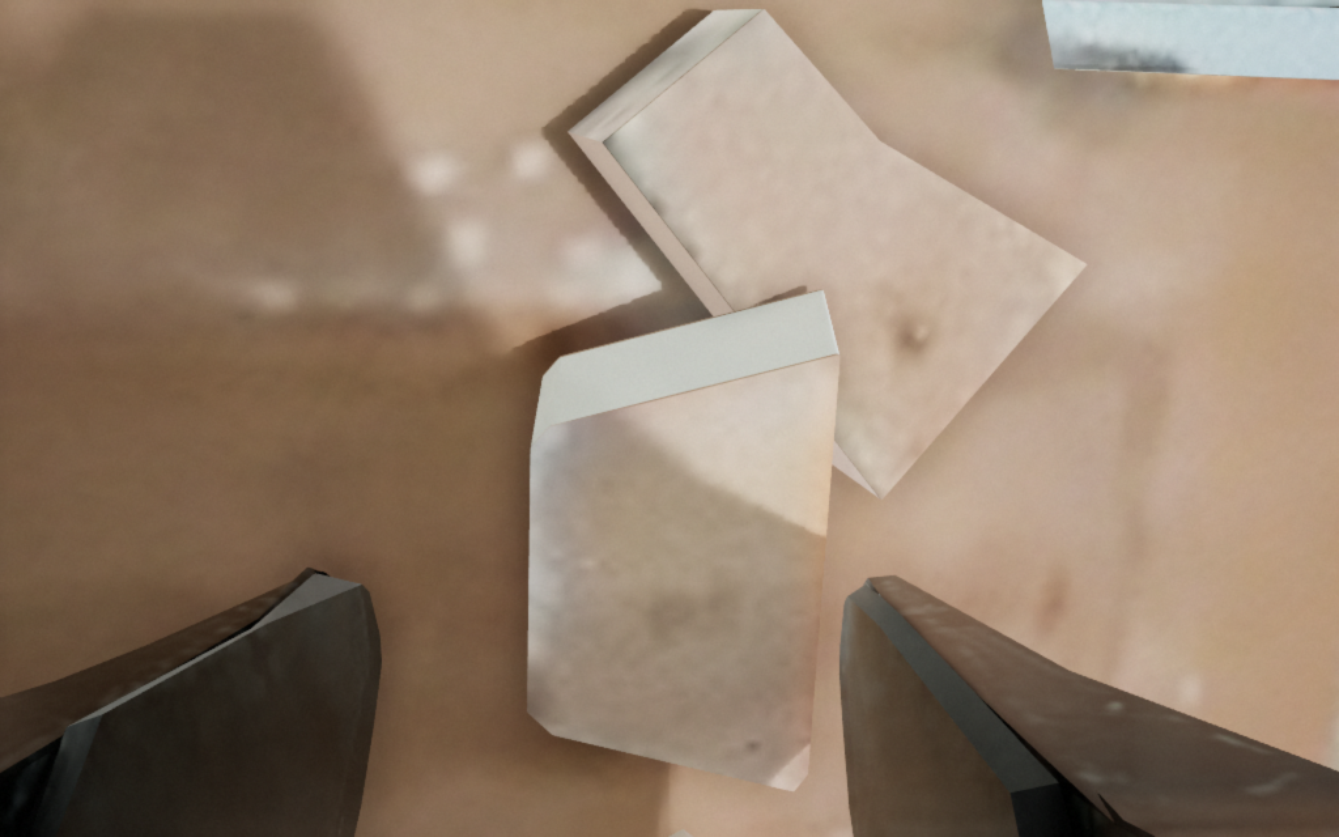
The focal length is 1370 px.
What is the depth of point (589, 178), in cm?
12.8
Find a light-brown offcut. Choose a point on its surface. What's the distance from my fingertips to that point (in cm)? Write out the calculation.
Where the fingertips would meet: at (594, 566), depth ≈ 11.6 cm
Light-brown offcut: at (851, 221), depth ≈ 12.3 cm
Ahead = object depth - fingertip depth = 12.3 - 11.6 = 0.7 cm
Right of the fingertips ≈ 2.3 cm
Down from the fingertips ≈ -3.0 cm
Total distance = √(ahead² + right² + down²) = √(0.7² + 2.3² + (-3.0)²) = 3.8 cm
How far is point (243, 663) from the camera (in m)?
0.086
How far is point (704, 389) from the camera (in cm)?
11.1
